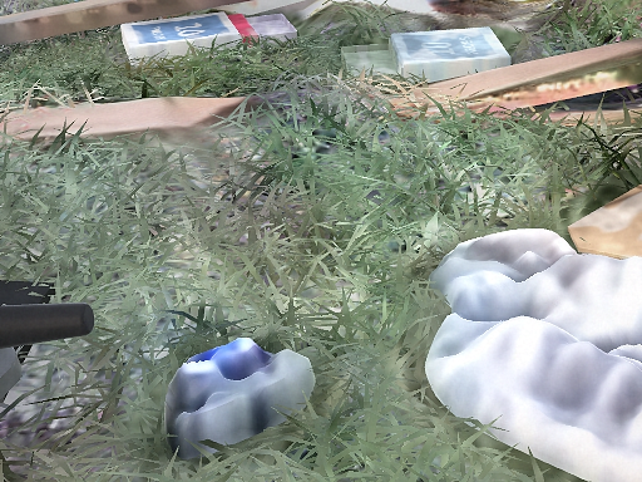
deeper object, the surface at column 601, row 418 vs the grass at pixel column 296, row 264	The grass at pixel column 296, row 264.
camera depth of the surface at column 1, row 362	0.395 m.
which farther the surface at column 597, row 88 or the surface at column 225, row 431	The surface at column 597, row 88.
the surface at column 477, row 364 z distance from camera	0.362 m.
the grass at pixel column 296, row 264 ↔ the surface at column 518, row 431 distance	0.136 m.
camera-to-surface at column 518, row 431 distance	0.343 m.
